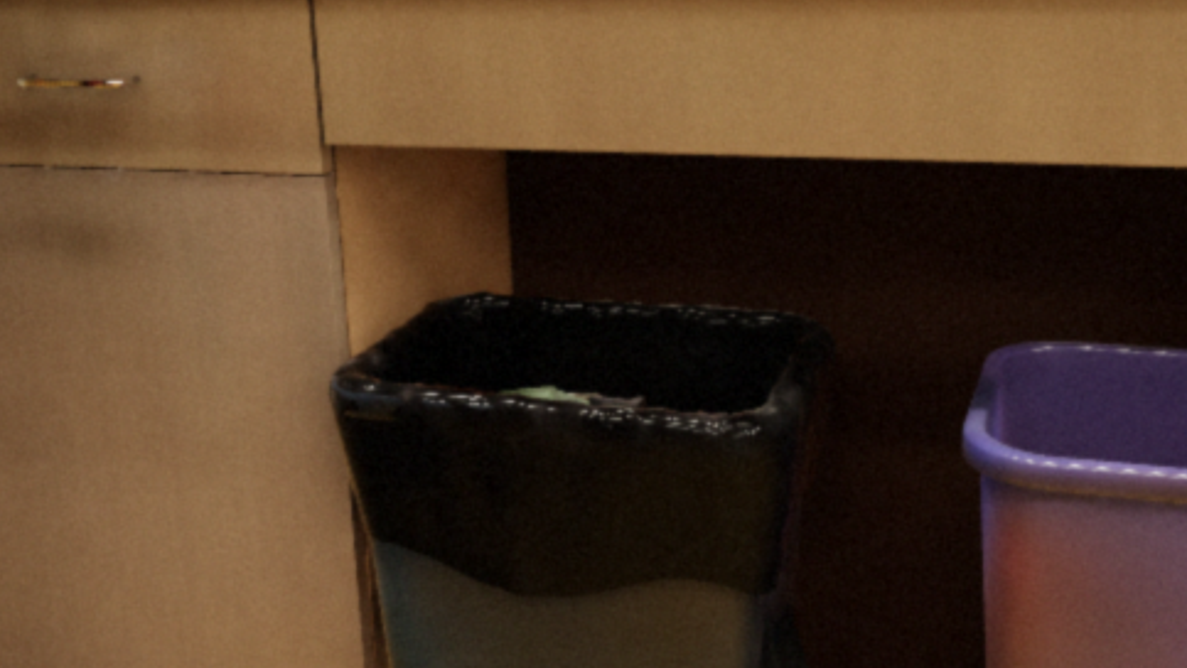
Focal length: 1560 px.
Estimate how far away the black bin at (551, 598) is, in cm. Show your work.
True size ≈ 35.3 cm
Opposite edges: (383, 623), (798, 633)
Size in the image = √((798 - 383)² + (633 - 623)²) = 415 px
Depth = focal length × true size / size in the image = 1560 × 35.3 / 415 = 132.7 cm
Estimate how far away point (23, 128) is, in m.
1.34
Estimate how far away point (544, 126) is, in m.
1.18
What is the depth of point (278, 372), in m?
1.32
